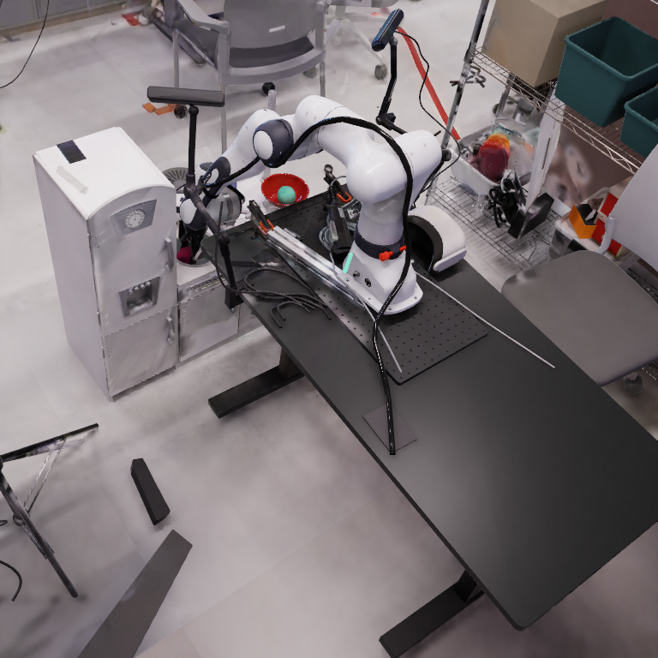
The z-distance from the camera to the toy fridge door seen at column 140, row 236 is 2.17 m.
Looking through the camera, the toy cupboard door seen at column 216, row 320 is about 2.70 m away.
Between the spot at column 122, row 219 and the toy freezer door seen at column 139, row 340, the one closer to the camera is the spot at column 122, row 219.
